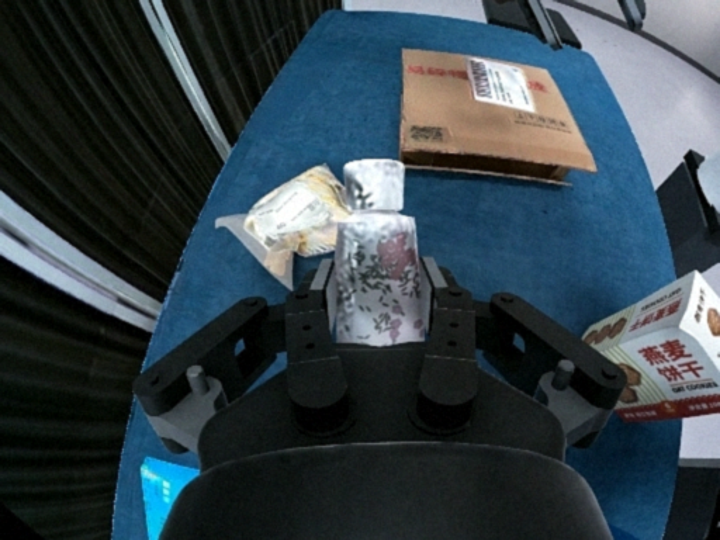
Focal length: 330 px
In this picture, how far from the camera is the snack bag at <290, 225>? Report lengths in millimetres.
The depth is 276 millimetres.
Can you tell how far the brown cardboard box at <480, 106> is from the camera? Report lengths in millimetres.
Looks like 296 millimetres.
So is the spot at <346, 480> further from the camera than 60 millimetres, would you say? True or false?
False
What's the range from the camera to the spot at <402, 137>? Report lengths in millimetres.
I'd say 282 millimetres.
